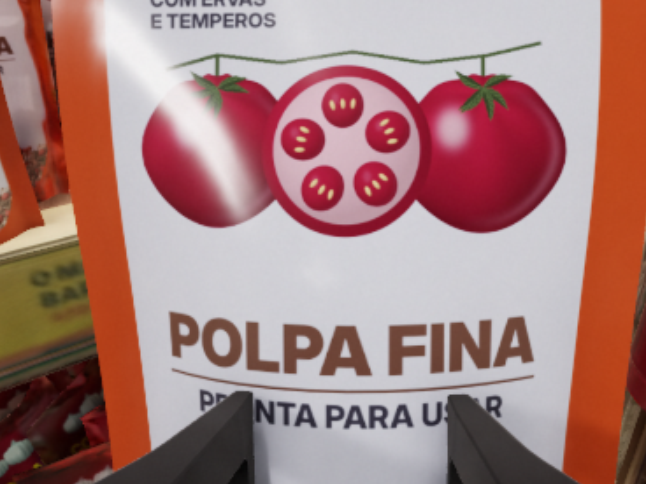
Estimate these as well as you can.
Let me know the depth of the surface at (158,183). No need to be exact.
approx. 0.11 meters
Is the surface at (30,41) at a shallower depth than the surface at (139,176)? Return a boolean.
false
At what distance from the camera does the surface at (255,469) appear? No need to be exact.
approx. 0.10 meters
The surface at (255,469) from the surface at (158,183), distance? No need to be exact.
approx. 0.06 meters
Say how far the surface at (123,306) is from the surface at (30,41). No need to be exact.
approx. 0.27 meters
